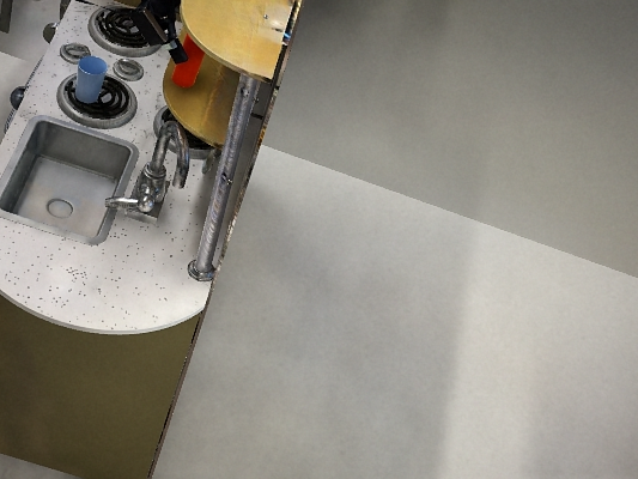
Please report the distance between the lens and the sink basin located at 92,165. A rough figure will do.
about 2.6 meters

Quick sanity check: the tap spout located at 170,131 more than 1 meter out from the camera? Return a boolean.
true

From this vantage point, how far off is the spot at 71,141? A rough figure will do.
about 2.5 meters

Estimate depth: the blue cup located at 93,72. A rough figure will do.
about 2.6 meters

